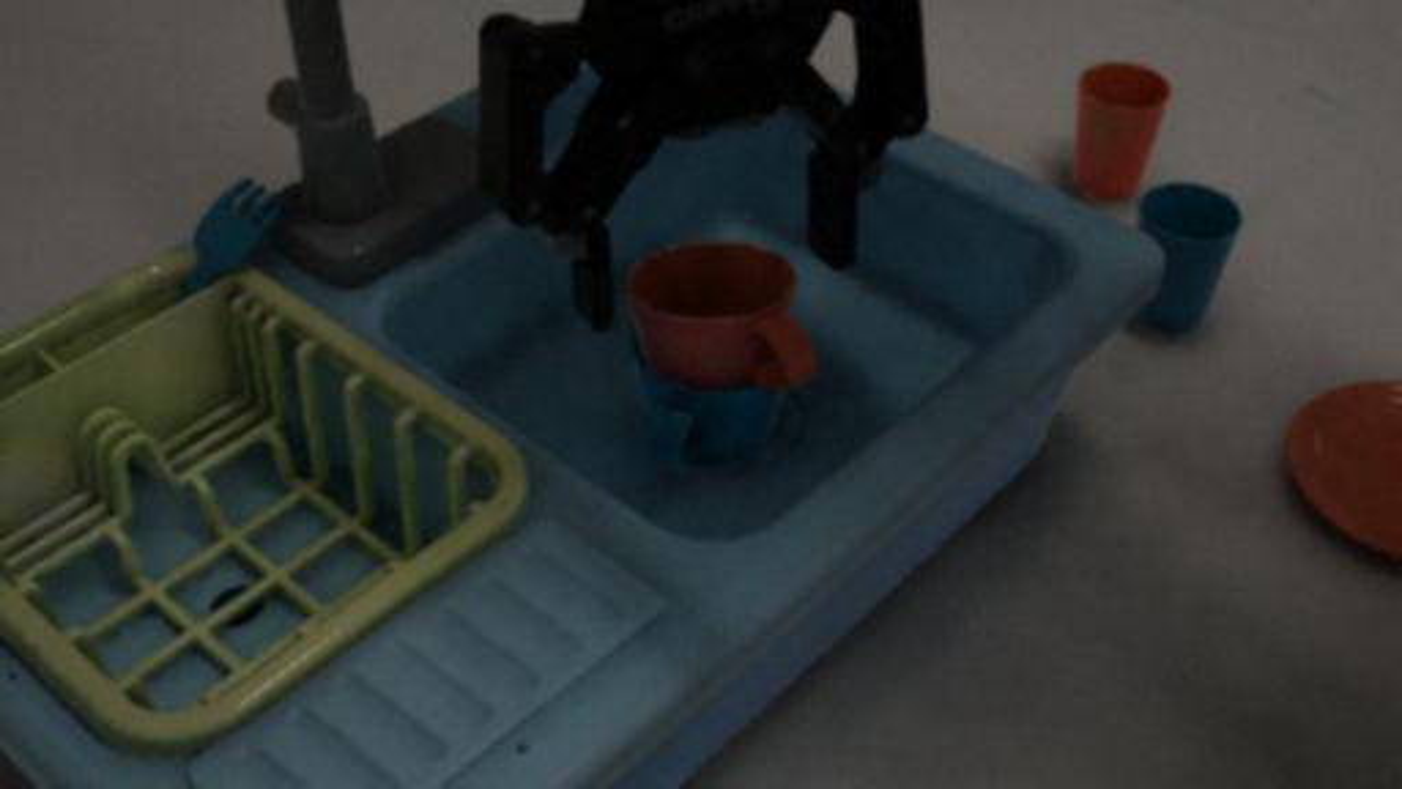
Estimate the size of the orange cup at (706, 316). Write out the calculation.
Actual span ~ 5.3 cm
Edge pixels: (633, 316), (791, 316)
Span in the image = 791 - 633 = 158 px
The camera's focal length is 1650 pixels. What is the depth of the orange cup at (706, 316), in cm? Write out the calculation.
Depth = focal length * actual span / span in the image = 1650 * 5.3 / 158 = 55.3 cm
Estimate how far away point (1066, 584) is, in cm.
59.1
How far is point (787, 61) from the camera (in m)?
0.511
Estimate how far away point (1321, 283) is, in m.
0.717
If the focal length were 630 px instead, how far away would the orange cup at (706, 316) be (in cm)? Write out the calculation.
Depth = focal length * actual span / span in the image = 630 * 5.3 / 158 = 21.1 cm
